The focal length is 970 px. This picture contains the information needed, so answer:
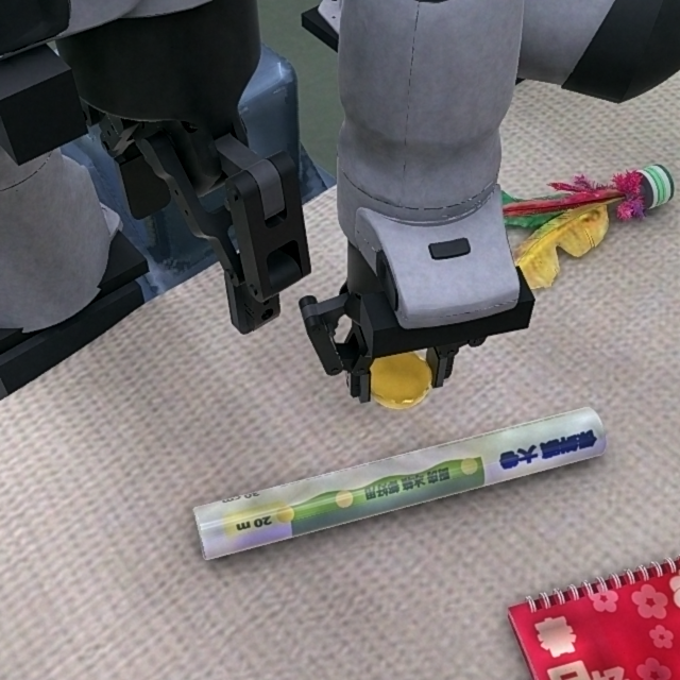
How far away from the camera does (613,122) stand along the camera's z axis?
38.77 inches

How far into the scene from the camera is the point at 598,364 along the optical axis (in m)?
0.799

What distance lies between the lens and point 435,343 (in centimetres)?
52.9

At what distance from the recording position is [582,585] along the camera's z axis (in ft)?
2.238

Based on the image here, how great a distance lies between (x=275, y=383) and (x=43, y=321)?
7.91 inches

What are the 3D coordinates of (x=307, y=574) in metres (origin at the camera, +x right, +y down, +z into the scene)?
(-0.023, 0.165, 0.687)

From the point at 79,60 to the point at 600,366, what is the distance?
1.857ft

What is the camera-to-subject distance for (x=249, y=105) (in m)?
0.979

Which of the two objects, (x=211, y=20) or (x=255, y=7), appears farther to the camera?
(x=255, y=7)

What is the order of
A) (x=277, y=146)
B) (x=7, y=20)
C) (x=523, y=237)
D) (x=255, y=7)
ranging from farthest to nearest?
(x=277, y=146), (x=523, y=237), (x=255, y=7), (x=7, y=20)

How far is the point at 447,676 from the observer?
64.3 cm

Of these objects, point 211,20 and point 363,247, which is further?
point 363,247

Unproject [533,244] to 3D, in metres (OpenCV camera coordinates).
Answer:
(0.172, -0.084, 0.864)

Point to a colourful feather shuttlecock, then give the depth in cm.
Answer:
(636,186), 88.0 cm

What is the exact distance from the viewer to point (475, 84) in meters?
0.439

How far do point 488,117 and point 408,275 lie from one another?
0.087 meters

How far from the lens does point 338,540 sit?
27.67 inches

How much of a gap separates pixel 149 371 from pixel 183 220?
10.39 inches
